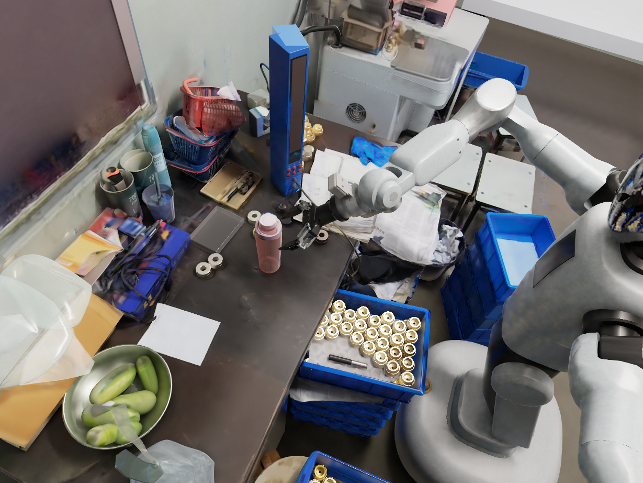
- the surface at (x=313, y=92) vs the blue gauge column at (x=284, y=133) nearer camera: the blue gauge column at (x=284, y=133)
- range delta the pink water bottle at (x=269, y=238) minus the plastic bag at (x=17, y=348): 28.0 centimeters
- sensor-to-white paper sheet at (x=186, y=339) distance: 111.8 centimeters
- the surface at (x=66, y=146) distance from lens: 104.2 centimeters
